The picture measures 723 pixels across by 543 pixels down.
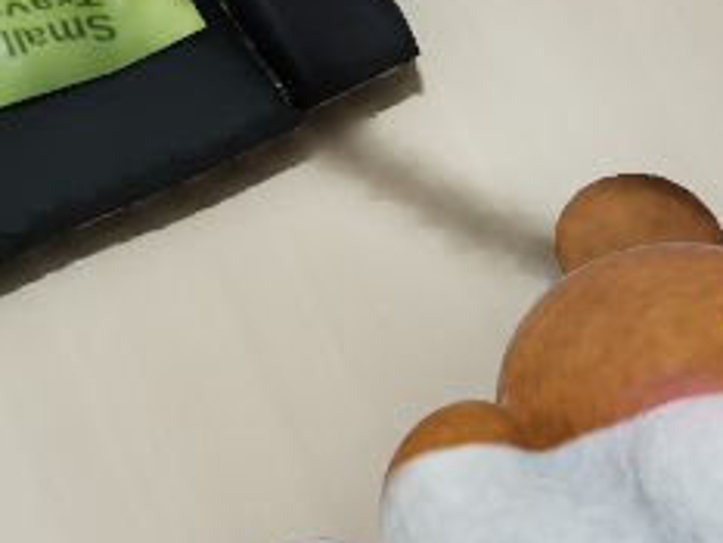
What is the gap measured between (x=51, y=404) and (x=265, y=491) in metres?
0.04

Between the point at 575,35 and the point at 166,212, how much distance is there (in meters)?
0.08

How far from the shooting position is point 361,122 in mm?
383

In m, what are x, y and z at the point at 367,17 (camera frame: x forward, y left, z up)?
(0.380, -0.001, 0.042)

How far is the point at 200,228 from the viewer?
36.7cm

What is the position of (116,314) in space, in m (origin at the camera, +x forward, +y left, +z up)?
(0.356, 0.038, -0.007)

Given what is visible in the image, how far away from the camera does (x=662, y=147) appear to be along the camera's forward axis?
0.39 metres

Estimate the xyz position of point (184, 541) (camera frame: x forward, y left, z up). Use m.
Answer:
(0.341, 0.026, -0.040)

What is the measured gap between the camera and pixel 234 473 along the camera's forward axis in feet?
1.14

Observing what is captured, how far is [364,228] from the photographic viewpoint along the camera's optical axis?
374 mm

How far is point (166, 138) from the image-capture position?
360 mm

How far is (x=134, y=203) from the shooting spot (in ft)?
1.17

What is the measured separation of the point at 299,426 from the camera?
1.160ft

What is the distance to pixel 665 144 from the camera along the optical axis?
395 millimetres

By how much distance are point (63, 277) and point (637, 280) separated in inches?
3.71
